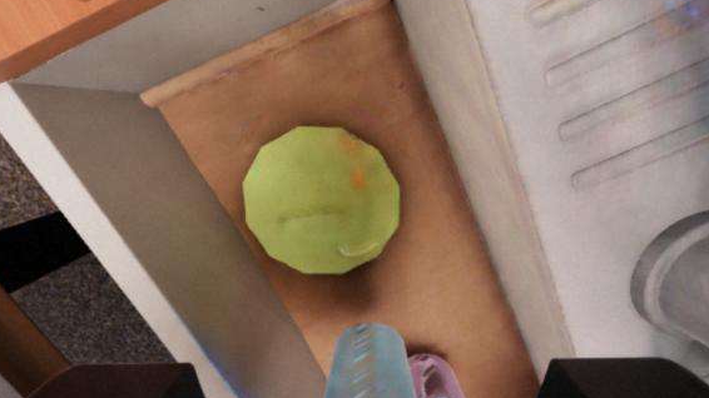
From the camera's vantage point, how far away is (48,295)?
2.444 feet

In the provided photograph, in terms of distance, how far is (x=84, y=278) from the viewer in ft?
2.39

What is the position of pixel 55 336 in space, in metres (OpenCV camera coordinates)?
(-0.704, 0.327, 0.774)

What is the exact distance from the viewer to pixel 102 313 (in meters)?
0.75

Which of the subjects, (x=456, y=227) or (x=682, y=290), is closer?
(x=682, y=290)

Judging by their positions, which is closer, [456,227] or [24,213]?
[456,227]

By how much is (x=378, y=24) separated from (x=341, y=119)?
0.187ft

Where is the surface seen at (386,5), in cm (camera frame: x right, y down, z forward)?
(1.9, -10.9, 17.9)

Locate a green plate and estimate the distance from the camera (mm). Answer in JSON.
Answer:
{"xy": [336, 195], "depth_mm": 199}

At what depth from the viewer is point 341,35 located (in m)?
0.18

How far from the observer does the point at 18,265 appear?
19.4 cm

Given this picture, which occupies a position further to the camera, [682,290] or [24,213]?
[24,213]

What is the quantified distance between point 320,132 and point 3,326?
0.17 meters

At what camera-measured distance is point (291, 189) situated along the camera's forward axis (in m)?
0.20

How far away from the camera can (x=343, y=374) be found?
13.5cm

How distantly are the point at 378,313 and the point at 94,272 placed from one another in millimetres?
781

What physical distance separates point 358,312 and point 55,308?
885 millimetres

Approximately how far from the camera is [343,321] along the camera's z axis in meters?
0.23
